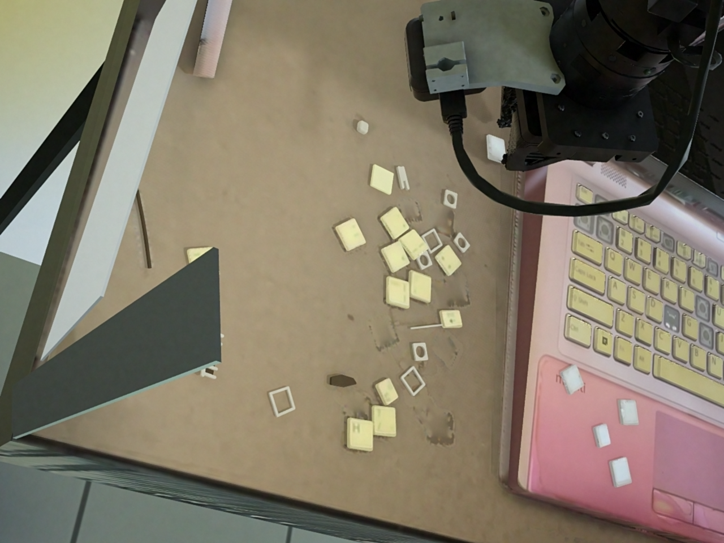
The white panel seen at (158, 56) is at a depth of 36 cm.
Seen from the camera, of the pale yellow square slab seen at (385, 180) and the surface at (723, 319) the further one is the surface at (723, 319).
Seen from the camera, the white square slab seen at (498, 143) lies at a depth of 56 cm.
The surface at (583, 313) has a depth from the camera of 54 cm.
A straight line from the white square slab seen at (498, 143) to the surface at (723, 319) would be 22 cm long.
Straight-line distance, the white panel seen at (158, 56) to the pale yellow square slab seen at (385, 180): 17 cm.
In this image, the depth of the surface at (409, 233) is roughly 49 cm.
